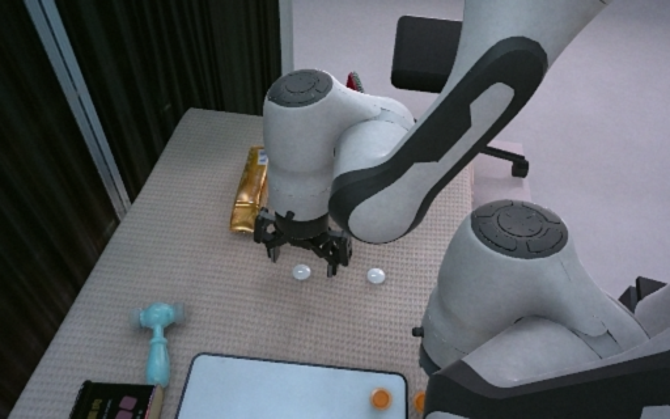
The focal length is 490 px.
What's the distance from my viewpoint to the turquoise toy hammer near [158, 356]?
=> 66.4 cm
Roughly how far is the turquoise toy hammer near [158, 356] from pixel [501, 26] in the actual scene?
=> 57.1 cm
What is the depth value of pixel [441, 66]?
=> 166.4 cm
